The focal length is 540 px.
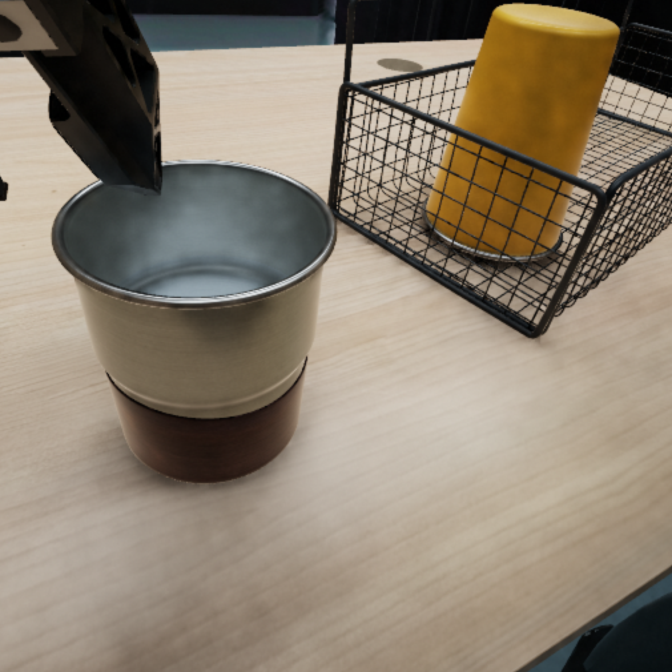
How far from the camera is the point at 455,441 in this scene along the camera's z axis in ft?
0.686

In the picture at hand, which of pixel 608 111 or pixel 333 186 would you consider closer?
pixel 333 186

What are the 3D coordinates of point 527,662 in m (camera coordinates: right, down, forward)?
(0.053, 0.090, 0.155)

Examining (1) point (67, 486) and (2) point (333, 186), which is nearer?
(1) point (67, 486)

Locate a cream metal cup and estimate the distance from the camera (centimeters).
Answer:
(205, 332), 13.4 centimeters

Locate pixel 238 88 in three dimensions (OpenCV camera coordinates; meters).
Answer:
(-0.089, -0.228, 0.485)

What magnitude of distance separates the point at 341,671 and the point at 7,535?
106mm

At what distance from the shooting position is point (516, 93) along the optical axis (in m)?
0.252

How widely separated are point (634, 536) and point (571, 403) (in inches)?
2.30

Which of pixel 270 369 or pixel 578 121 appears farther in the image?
pixel 578 121

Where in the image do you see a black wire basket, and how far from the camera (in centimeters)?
(600, 205), 20.9 centimeters

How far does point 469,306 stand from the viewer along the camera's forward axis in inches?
10.76

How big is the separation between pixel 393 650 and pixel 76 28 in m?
0.161

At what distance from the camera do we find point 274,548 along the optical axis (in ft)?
0.559

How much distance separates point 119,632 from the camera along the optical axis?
14.9cm

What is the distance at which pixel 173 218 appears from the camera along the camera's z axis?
0.614 ft

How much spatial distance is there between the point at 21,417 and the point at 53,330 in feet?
0.156

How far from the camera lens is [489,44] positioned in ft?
0.841

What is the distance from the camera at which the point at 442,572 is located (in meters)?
0.171
